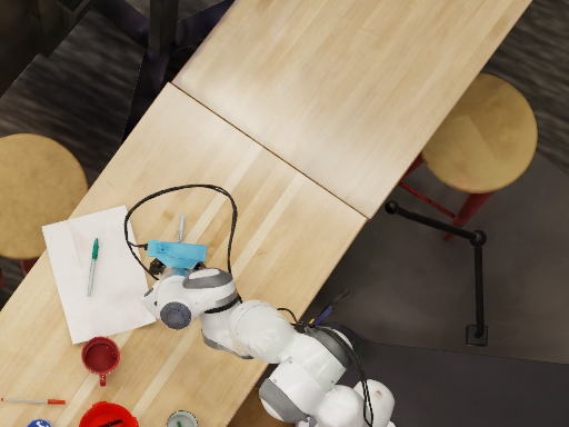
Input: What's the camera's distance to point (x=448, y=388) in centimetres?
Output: ~412 centimeters
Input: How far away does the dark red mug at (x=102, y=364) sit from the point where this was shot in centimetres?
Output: ~400 centimeters
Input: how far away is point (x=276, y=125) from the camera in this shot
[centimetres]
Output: ~416 centimeters
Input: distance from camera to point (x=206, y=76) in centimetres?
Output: ~417 centimeters
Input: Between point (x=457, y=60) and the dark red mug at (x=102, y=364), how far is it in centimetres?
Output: ~116 centimeters
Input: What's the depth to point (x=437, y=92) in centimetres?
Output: ~422 centimeters
